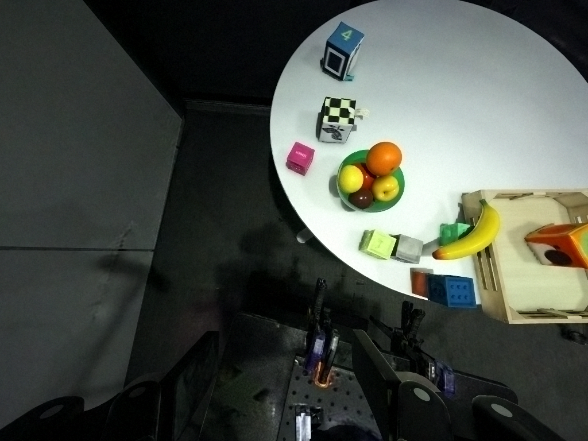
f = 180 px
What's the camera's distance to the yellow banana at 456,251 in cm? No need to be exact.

Around 38 centimeters

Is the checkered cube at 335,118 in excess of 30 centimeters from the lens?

Yes

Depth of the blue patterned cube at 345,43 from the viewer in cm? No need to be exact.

Around 47 centimeters

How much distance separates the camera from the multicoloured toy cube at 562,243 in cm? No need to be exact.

Around 39 centimeters

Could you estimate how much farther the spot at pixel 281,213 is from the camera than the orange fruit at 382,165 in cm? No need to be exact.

Around 86 centimeters

